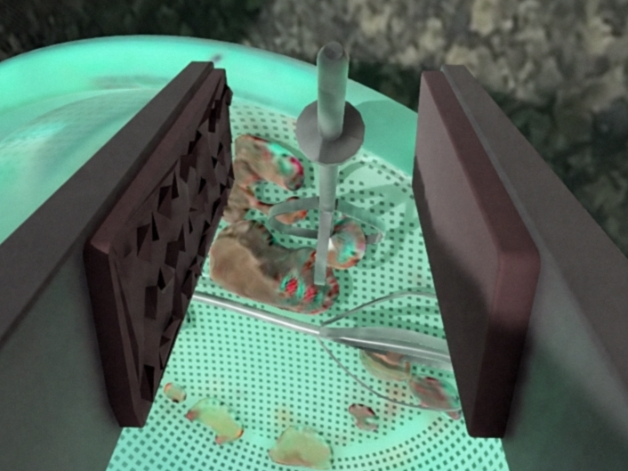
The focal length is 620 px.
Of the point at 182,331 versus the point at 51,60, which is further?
the point at 182,331

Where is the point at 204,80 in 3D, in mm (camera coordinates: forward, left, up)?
(87, 15, 22)

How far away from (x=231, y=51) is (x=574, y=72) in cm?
13.7

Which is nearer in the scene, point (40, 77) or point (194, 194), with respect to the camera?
point (194, 194)

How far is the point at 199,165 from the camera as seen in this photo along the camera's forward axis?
7.6 centimetres

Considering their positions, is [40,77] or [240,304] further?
[240,304]

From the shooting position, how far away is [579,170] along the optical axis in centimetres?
24.1

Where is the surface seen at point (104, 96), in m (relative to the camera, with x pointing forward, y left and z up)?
(0.200, 0.067, 0.045)

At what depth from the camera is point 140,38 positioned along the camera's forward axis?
161 millimetres

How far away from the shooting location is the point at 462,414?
295 mm

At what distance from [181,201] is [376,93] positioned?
0.094 m

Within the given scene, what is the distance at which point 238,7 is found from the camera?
0.247 meters

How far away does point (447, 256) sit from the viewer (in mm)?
67

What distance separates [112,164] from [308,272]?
8.46 inches

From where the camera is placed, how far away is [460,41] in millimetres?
231

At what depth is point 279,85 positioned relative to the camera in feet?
0.489

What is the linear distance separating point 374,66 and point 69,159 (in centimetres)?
13.1
